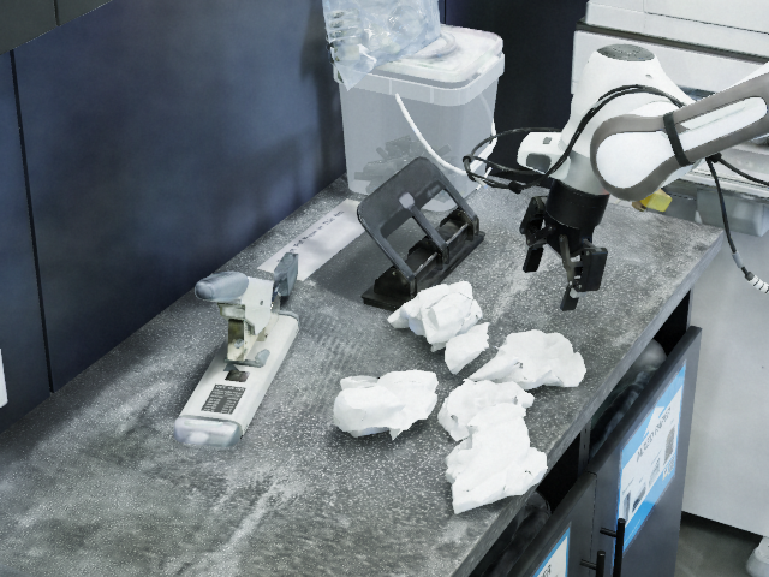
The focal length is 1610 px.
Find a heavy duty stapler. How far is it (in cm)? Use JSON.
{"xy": [243, 346], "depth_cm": 209.9}
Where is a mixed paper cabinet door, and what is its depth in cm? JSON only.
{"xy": [647, 528], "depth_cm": 261.1}
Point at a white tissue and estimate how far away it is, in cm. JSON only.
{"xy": [526, 363], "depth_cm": 211.9}
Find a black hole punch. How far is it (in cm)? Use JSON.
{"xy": [386, 296], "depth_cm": 232.3}
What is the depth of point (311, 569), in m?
1.81
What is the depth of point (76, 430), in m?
2.05
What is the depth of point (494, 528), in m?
1.90
